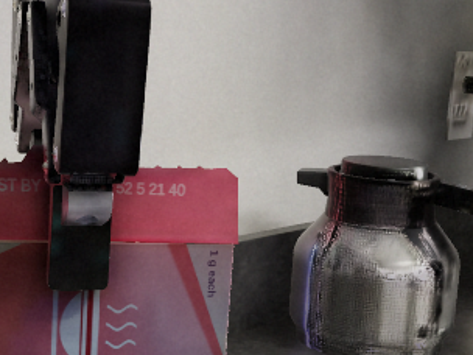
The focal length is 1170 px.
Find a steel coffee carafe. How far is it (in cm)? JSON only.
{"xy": [367, 239], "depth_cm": 104.4}
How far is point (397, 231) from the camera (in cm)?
104.7
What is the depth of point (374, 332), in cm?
104.2
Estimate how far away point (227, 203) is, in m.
0.44
